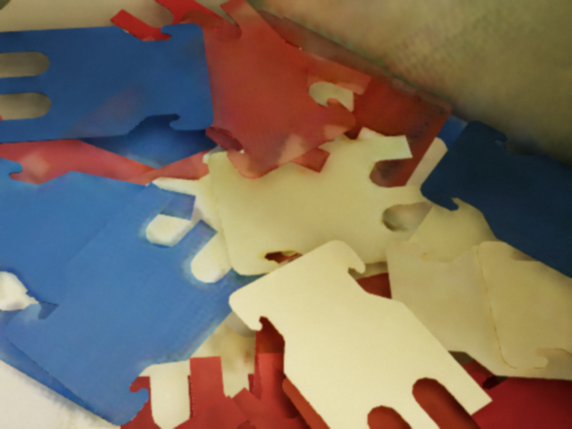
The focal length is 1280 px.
Give the depth of the blue plate at (521, 184) relative to the camera. Answer in mm.
Answer: 494 mm
What's the range from the camera to pixel (311, 59) (mm)?
Answer: 511 mm
Let me know whether the red plate at (287, 114) is farther from the camera than 780 mm. (yes/no)
Answer: no
